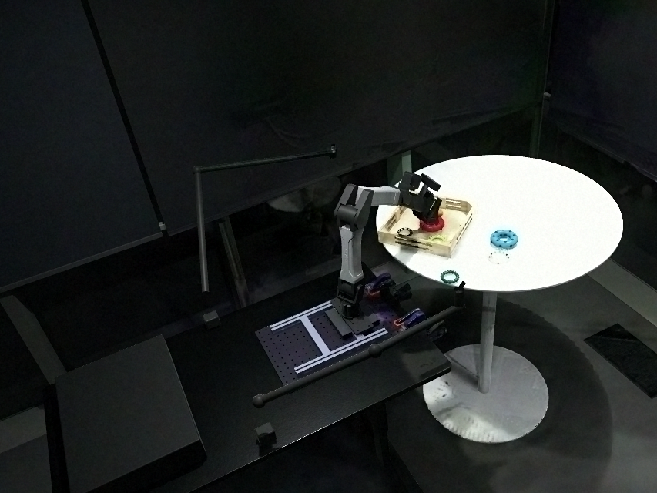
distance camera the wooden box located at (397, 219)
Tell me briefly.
Close to 2.36 m.
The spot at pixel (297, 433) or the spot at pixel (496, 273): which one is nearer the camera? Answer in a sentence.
The spot at pixel (297, 433) sits closer.
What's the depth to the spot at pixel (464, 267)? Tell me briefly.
2.10 m from the camera.
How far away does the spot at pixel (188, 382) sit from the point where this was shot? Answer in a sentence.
Its depth is about 1.99 m.
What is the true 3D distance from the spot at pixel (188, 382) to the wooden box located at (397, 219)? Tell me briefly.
Somewhere around 0.99 m.
